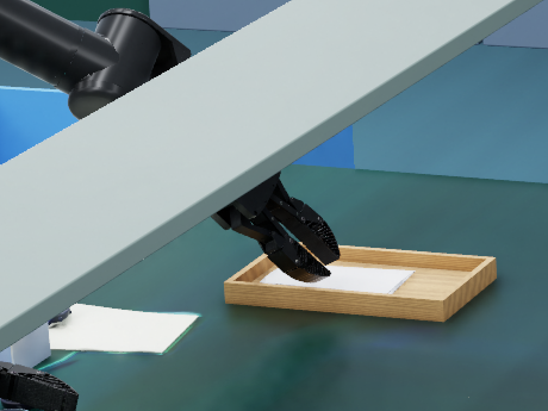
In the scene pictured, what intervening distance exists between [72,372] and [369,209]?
63.9 cm

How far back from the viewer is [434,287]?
4.497 metres

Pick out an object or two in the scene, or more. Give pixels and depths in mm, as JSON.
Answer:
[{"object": "wooden tray", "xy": [479, 282], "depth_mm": 4493}, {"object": "white sheet", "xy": [116, 328], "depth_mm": 4446}]

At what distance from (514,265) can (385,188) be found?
365 mm

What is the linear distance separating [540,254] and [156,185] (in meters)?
1.353

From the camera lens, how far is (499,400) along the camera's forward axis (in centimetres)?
414.7

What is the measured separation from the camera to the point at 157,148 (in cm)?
343.7

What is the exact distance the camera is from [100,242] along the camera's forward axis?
3184mm

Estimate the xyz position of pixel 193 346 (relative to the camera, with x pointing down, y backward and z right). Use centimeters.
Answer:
(15.6, -437.8, -8.9)

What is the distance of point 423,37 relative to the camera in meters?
3.744

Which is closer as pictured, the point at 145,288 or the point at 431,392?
the point at 431,392

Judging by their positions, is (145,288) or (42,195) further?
(145,288)

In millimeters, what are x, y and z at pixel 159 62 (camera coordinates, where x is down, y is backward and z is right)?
(-160, -4440, -129)

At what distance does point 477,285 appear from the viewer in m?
4.487

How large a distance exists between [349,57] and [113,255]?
60.1 centimetres

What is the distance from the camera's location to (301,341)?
4.370 metres

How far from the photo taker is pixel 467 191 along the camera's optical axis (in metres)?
4.878
